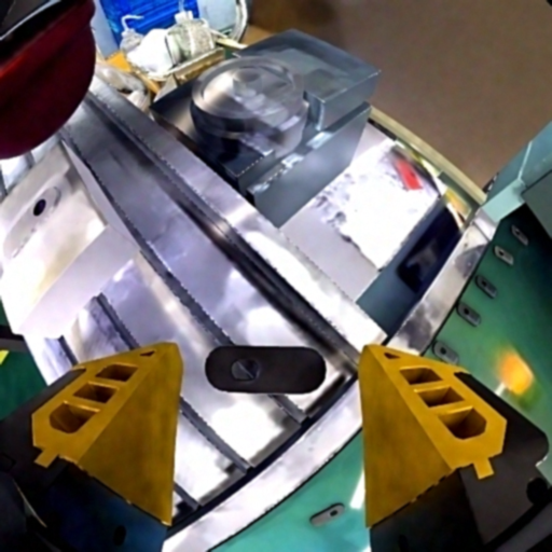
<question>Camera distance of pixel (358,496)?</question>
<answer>0.271 metres</answer>
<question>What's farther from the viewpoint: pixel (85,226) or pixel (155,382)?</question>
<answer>pixel (85,226)</answer>
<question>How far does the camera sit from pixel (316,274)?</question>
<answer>0.122 metres</answer>
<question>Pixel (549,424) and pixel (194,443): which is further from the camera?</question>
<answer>pixel (549,424)</answer>
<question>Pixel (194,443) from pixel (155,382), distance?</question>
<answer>0.053 metres</answer>
